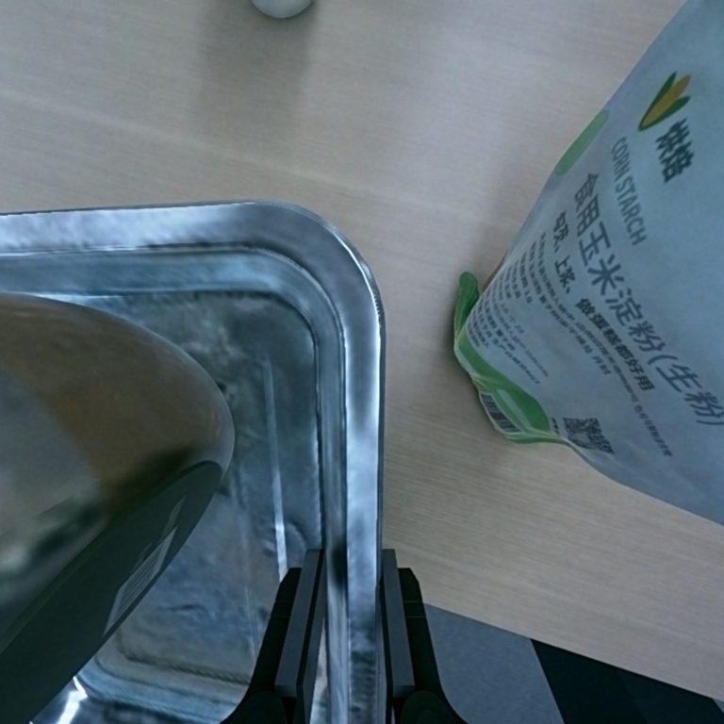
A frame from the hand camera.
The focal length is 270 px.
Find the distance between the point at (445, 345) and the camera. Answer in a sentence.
The camera sees the point at (445, 345) at a depth of 20.6 cm.
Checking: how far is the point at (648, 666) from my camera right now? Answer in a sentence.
The camera depth at the point at (648, 666) is 25.2 cm.
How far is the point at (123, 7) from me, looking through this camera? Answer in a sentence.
The range from the camera to the point at (123, 7) is 17.9 cm.
